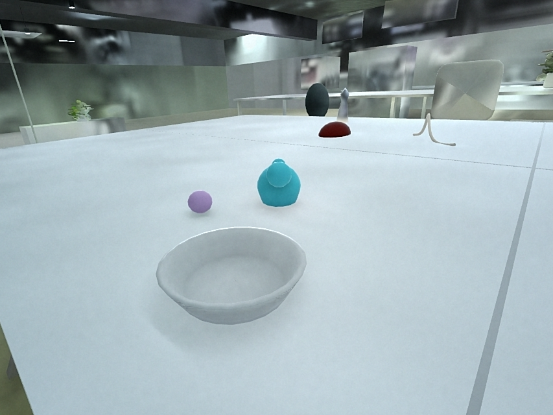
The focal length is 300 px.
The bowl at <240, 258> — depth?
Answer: approximately 235 mm
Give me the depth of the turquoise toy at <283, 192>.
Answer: approximately 333 mm
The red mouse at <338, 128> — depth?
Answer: approximately 787 mm
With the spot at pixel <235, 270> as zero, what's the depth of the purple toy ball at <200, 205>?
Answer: approximately 100 mm
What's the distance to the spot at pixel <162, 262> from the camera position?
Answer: approximately 197 mm
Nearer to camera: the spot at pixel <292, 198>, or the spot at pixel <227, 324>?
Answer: the spot at pixel <227, 324>
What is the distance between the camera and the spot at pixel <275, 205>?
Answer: approximately 343 mm
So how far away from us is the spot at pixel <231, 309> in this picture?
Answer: approximately 157 mm
